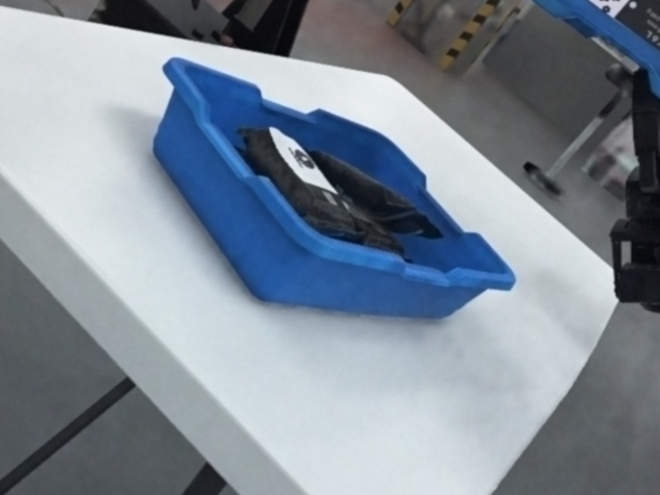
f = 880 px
**Question:** Find the real distance, not the image one, between the black packet @ [272, 149] and the spot at [178, 53]. Measure in cm. Format: JSON
**Answer:** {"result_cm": 33.0}

**Question:** Depth reading at the black packet @ [272, 149]? Measure in cm. Format: JSON
**Answer:** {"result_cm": 72.9}

**Question:** Determine the distance from the spot at [361, 453] to the spot at [569, 250]. Measure in cm. Format: JSON
**Answer:** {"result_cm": 98.5}

